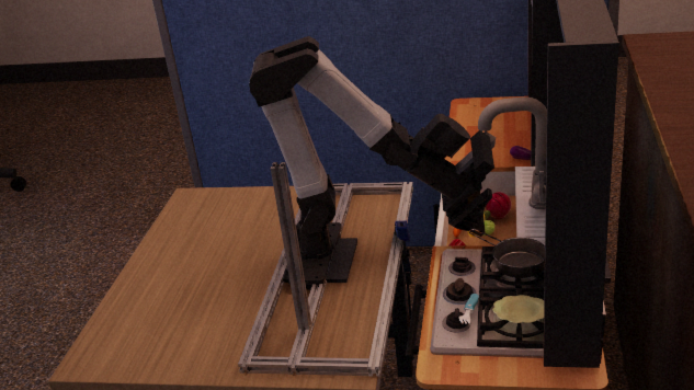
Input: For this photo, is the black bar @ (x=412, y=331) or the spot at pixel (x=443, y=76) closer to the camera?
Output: The black bar @ (x=412, y=331)
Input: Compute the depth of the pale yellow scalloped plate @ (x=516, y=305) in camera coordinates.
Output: 1.38 meters
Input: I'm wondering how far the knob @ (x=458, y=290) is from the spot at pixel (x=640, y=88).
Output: 0.57 meters
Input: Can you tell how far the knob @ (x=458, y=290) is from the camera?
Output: 1.42 meters
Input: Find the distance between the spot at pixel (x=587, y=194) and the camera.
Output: 1.12 meters
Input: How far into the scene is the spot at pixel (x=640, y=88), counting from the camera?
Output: 1.62 meters
